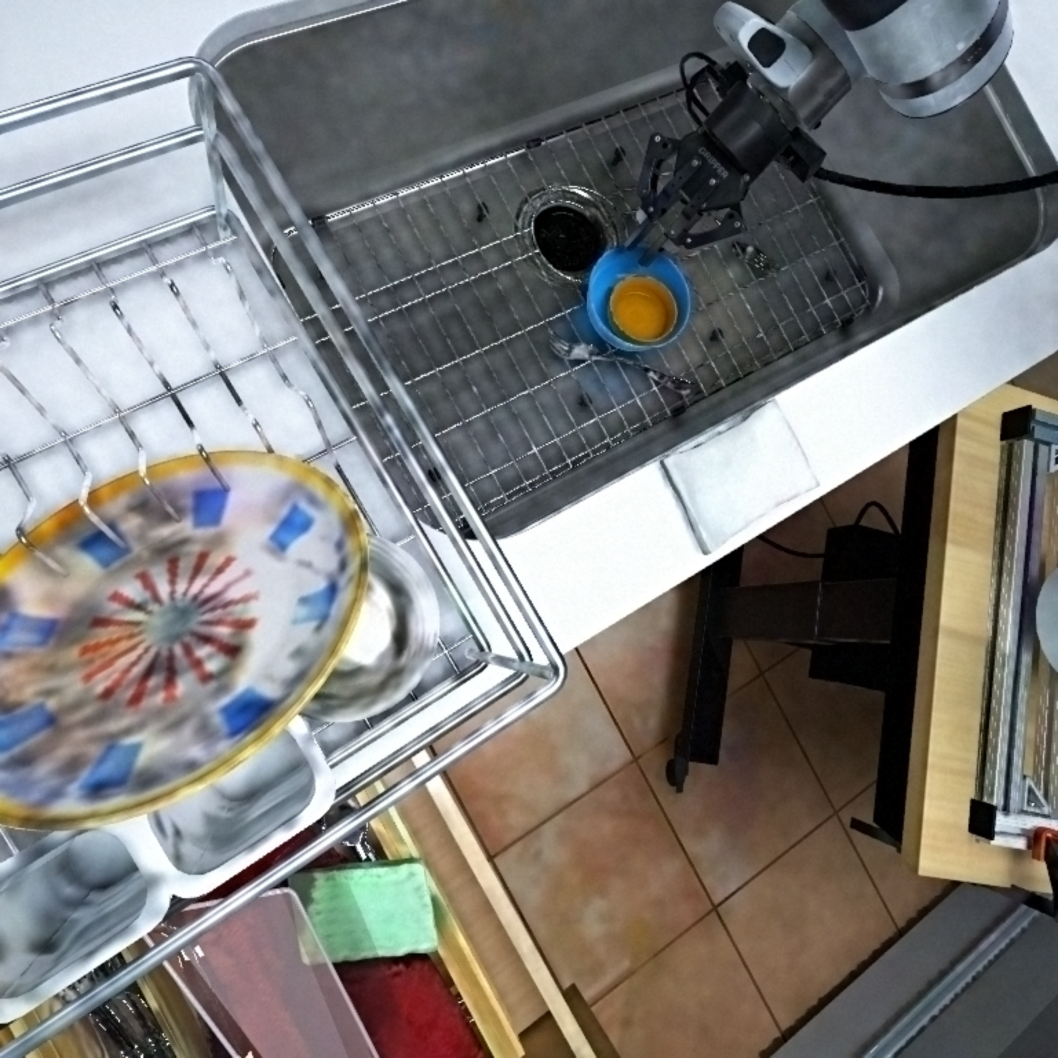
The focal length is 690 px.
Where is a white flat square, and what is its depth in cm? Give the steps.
Pixel: (748, 478)
Opposite edges: (716, 435), (761, 516)
Apparent span = √((761 − 716)² + (516 − 435)²) = 93 px
Actual span ≈ 7.0 cm
Depth = focal length × actual span ÷ apparent span = 690 × 7.0 ÷ 93 = 51.9 cm
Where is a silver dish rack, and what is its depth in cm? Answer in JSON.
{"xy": [262, 885], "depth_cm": 31.0}
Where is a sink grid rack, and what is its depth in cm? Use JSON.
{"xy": [846, 321], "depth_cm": 86.1}
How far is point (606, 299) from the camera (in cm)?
77.7
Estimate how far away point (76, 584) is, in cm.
37.6
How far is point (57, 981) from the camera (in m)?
0.284
